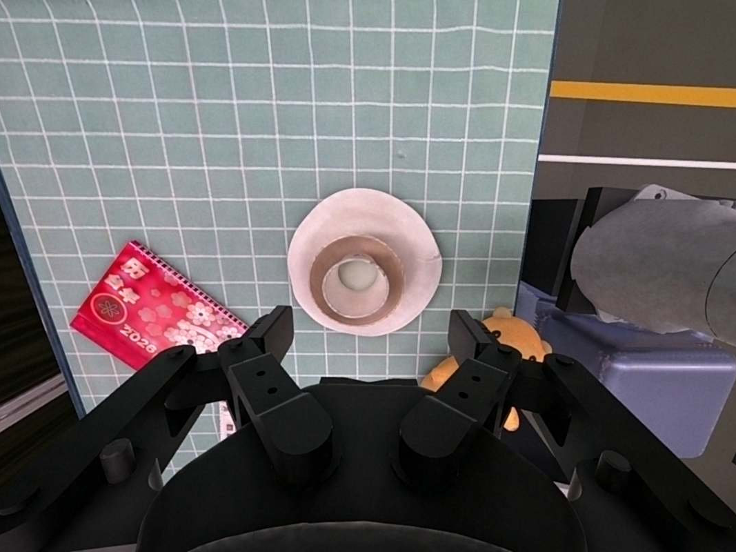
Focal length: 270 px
- depth at the white cup at [363, 293]: 36.1 cm.
- the surface at [519, 430] depth (from camera): 59.8 cm.
- the surface at [234, 158] distance to camera: 34.4 cm.
- dist the white cup at [363, 293] to the surface at [234, 158]: 24.0 cm.
- camera distance difference the surface at [187, 297] vs the surface at [225, 367]: 29.4 cm.
- the surface at [134, 173] range from camera: 35.0 cm.
- further back: the surface at [537, 281] or the surface at [178, 29]: The surface at [537, 281].
